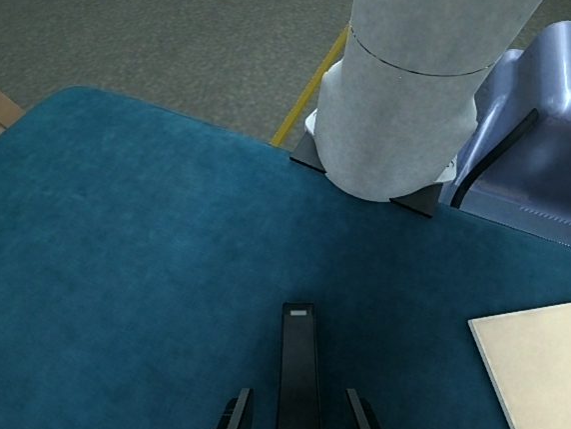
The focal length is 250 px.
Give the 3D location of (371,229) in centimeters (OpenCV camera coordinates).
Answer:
(9.1, 1.6, 26.3)

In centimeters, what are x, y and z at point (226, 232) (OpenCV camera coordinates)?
(-6.1, 1.9, 27.0)

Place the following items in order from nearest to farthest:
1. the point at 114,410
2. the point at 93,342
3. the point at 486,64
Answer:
the point at 486,64, the point at 114,410, the point at 93,342

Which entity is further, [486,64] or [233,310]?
[233,310]

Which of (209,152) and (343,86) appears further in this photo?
(209,152)

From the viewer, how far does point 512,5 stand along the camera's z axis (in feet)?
0.398

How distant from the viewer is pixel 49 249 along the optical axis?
0.894 feet

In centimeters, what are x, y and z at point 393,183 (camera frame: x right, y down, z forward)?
(11.1, -3.2, 25.3)

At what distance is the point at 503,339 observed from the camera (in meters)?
0.207

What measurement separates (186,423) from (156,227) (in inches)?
6.93

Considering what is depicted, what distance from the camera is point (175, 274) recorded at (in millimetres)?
254

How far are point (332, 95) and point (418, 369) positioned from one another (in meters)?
0.251

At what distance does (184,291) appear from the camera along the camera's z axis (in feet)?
0.810

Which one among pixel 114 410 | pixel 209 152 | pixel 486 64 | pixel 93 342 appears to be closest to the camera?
pixel 486 64

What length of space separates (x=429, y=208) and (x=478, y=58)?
0.493 feet

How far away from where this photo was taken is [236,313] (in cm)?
23.6

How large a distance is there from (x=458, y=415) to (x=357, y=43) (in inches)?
11.41

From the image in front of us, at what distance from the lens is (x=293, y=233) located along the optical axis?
0.265 meters

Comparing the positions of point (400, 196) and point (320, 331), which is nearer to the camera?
point (320, 331)

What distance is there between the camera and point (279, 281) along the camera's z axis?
246mm

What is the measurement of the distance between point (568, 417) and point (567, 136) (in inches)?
12.91

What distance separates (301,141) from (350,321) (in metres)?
0.206

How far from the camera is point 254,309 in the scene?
0.775 feet
